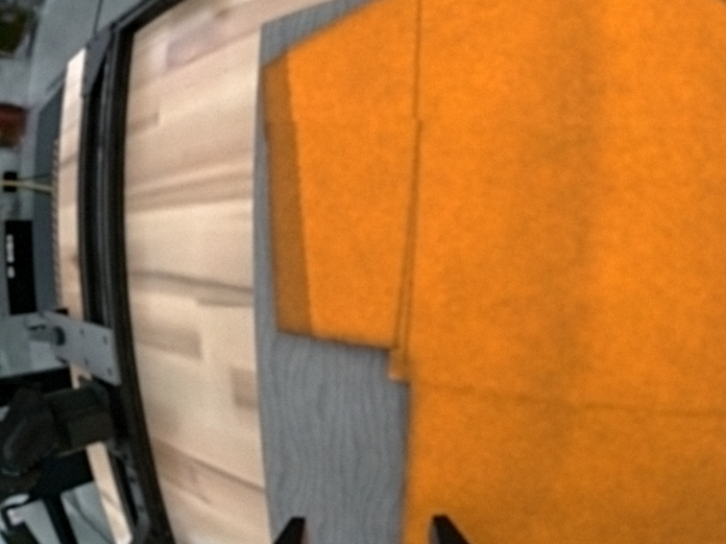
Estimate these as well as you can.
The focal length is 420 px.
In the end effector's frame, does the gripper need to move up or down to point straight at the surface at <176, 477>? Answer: down
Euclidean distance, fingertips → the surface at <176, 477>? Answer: 31.4 cm
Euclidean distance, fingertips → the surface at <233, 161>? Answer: 23.1 cm
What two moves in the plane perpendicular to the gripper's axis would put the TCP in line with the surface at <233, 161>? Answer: 8.3 cm left, 7.8 cm up
